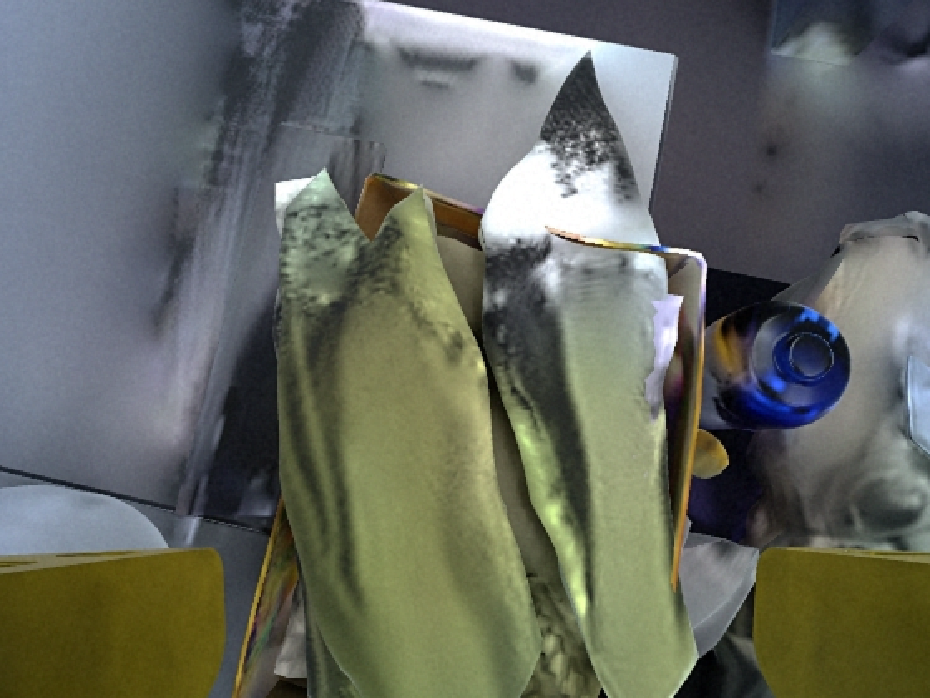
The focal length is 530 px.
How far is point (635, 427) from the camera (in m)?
0.171
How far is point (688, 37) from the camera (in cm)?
106.2
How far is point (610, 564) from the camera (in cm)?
16.1
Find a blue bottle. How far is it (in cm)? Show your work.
Position in the image: (796, 388)
Endpoints: (774, 300), (774, 430)
Apparent size = 430 − 300 = 130 px
Physical size ≈ 7.0 cm
Depth = focal length × physical size / apparent size = 530 × 7.0 / 130 = 28.5 cm
